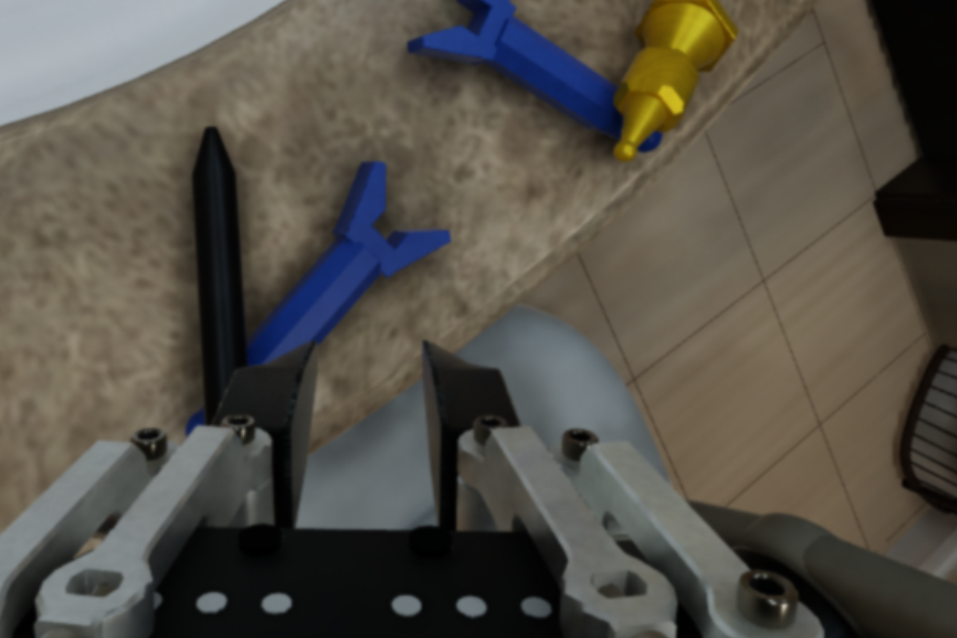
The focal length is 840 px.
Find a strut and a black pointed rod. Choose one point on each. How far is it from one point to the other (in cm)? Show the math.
Strut: pixel (347, 283), depth: about 24.7 cm
Black pointed rod: pixel (214, 234), depth: about 23.2 cm
Gap in the image plane: about 3.9 cm
Depth gap = 24.7 - 23.2 = 1.5 cm
Distance = sqrt(gap in the image plane^2 + depth gap^2) = sqrt(3.9^2 + 1.5^2) = 4.2 cm
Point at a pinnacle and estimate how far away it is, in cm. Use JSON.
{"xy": [670, 20], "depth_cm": 28.1}
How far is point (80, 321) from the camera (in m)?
0.235
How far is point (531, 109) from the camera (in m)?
0.288
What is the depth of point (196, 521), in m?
0.102
